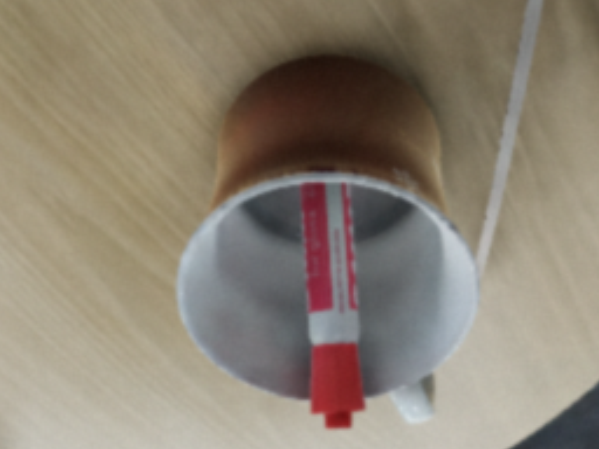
Q1. For the surface at column 66, row 391 and the surface at column 450, row 340, which is farther from the camera?
Options: the surface at column 66, row 391 | the surface at column 450, row 340
A1. the surface at column 66, row 391

Q2. For the surface at column 36, row 340 and the marker located at column 319, row 235, which is farther from the camera?
Options: the surface at column 36, row 340 | the marker located at column 319, row 235
A2. the surface at column 36, row 340

Q3. For the surface at column 99, row 354 and the surface at column 284, row 330, which is farther from the camera?
Options: the surface at column 99, row 354 | the surface at column 284, row 330
A3. the surface at column 99, row 354

Q4. For the surface at column 492, row 396 and the surface at column 197, row 52, which is farther from the camera?
Options: the surface at column 197, row 52 | the surface at column 492, row 396
A4. the surface at column 492, row 396

Q5. Estimate, in the real 3D scene, the distance from the marker located at column 319, row 235 to the surface at column 492, row 396.
Options: 44.1 centimetres | 20.6 centimetres
A5. 20.6 centimetres

